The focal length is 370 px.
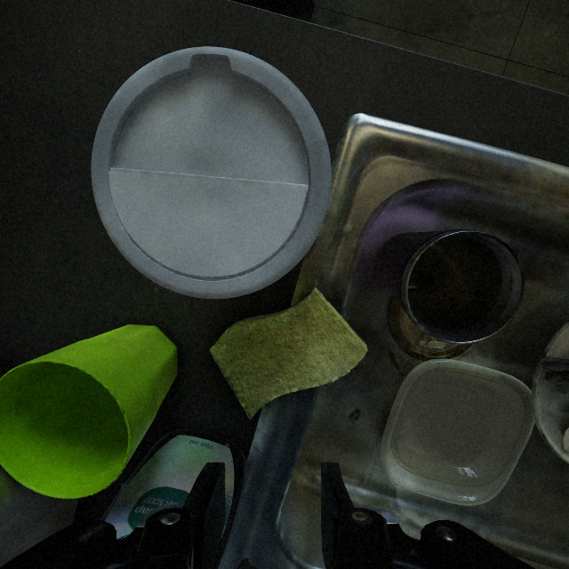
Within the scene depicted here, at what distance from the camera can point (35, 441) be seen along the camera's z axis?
0.238 metres

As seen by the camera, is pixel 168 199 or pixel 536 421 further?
pixel 536 421

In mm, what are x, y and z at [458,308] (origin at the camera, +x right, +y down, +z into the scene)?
(152, 21, 321)

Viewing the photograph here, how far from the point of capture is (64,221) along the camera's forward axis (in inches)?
12.01

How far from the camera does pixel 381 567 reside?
6.7 centimetres

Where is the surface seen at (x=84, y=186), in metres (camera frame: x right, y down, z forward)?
(-0.163, -0.080, 0.299)

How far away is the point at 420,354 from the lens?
0.441 meters

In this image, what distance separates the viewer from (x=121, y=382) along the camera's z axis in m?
0.215

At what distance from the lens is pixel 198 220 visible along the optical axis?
4.64 inches

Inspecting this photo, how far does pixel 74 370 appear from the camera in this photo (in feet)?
0.911

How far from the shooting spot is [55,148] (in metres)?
0.295

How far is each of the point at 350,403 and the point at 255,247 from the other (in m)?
0.378

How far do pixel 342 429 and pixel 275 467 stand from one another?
153 mm

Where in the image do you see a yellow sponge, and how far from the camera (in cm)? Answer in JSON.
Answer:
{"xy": [296, 364], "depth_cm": 29.2}

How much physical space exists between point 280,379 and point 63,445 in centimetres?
15.7

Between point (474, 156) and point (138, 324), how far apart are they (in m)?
0.298

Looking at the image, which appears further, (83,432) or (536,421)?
(536,421)

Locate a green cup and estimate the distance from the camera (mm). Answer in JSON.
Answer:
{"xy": [110, 402], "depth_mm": 300}

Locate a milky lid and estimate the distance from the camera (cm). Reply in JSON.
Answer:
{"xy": [461, 461], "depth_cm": 43.2}
